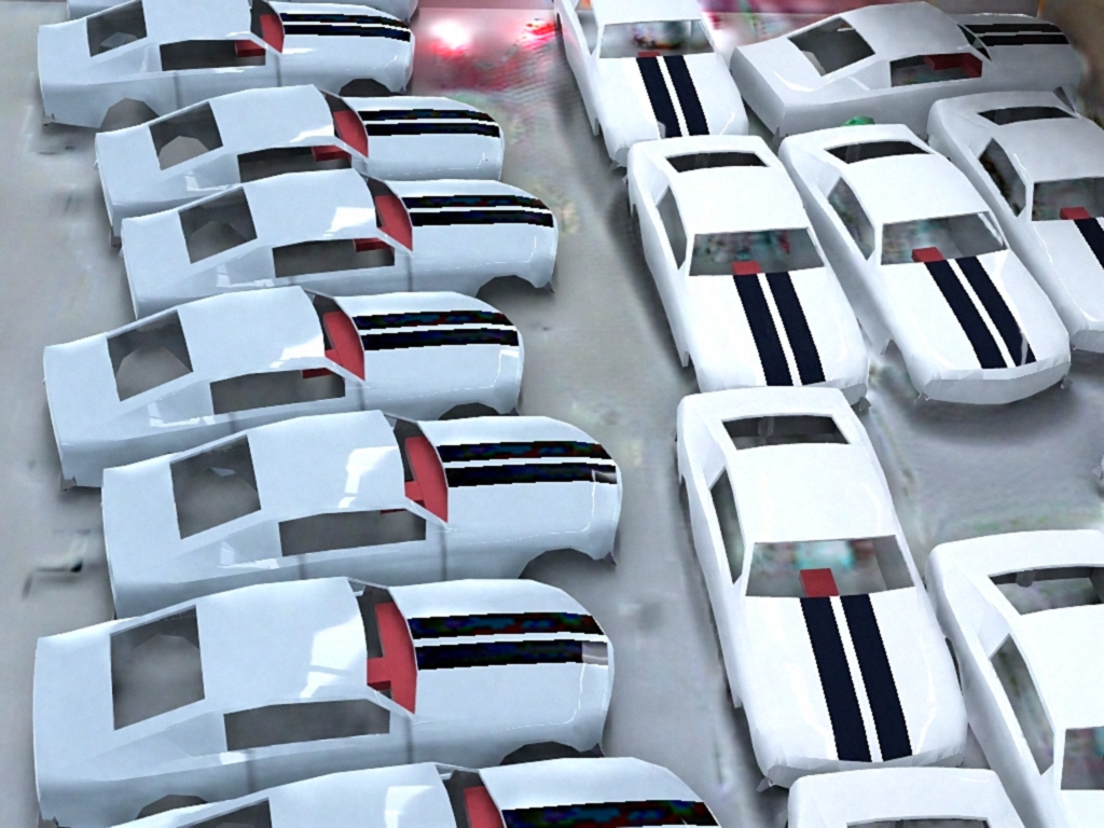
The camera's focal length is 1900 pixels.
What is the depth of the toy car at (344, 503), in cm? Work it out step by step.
Physical span ≈ 13.1 cm
Opposite edges: (103, 529), (620, 475)
Span in pixels = sqrt((620 - 103)^2 + (529 - 475)^2) = 520 px
Distance = focal length * physical span / span in pixels = 1900 * 13.1 / 520 = 47.9 cm
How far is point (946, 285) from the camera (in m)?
0.556
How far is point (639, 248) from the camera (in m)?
0.607
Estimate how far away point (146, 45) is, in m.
0.646
